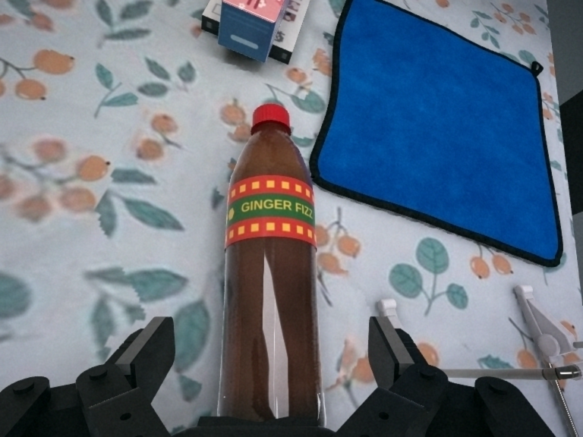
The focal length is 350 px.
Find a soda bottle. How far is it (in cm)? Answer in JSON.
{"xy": [263, 371], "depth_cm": 18.8}
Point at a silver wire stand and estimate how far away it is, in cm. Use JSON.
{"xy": [544, 323], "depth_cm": 30.7}
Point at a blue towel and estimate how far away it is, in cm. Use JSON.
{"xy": [395, 149], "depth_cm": 35.6}
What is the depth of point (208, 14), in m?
0.34
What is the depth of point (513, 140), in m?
0.41
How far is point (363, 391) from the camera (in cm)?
26.0
